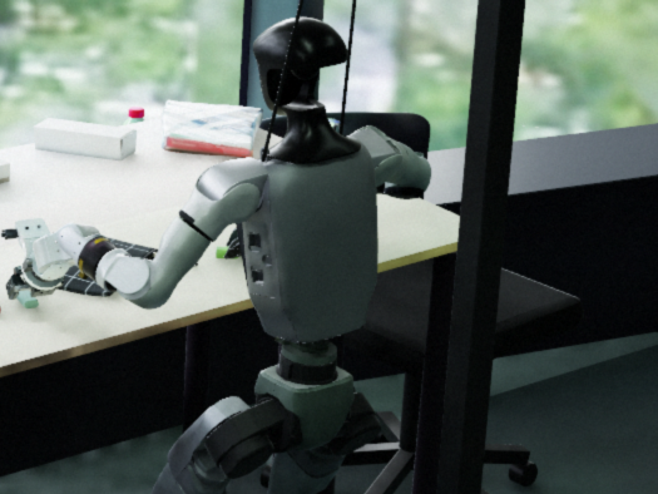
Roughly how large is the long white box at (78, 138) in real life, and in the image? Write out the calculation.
Physical size ≈ 18.8 cm
Edge pixels: (33, 132), (136, 146)
Apparent size = sqrt((136 - 33)^2 + (146 - 132)^2) = 104 px
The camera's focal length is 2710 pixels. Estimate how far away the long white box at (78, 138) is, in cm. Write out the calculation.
Depth = focal length * physical size / apparent size = 2710 * 18.8 / 104 = 489.9 cm
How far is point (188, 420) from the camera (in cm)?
535.9
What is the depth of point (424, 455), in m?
4.810
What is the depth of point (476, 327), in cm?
321.0
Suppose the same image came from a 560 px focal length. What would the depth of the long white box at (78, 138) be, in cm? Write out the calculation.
Depth = focal length * physical size / apparent size = 560 * 18.8 / 104 = 101.2 cm
